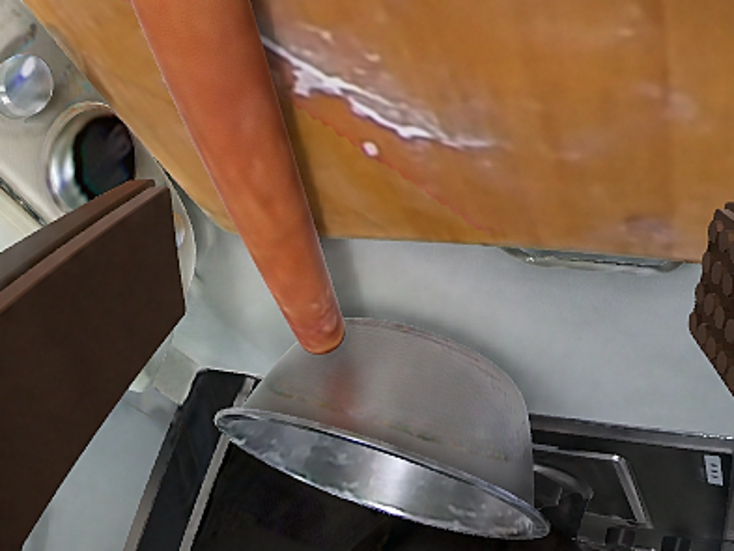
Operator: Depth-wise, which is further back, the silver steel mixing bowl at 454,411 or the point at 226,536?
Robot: The point at 226,536.
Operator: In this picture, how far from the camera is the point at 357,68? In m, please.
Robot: About 0.204 m.
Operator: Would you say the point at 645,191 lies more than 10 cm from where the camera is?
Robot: Yes.
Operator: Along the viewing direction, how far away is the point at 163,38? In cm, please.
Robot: About 17.0 cm.
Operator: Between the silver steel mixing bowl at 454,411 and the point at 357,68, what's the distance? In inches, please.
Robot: About 8.6 in.
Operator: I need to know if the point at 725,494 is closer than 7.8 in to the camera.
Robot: No.
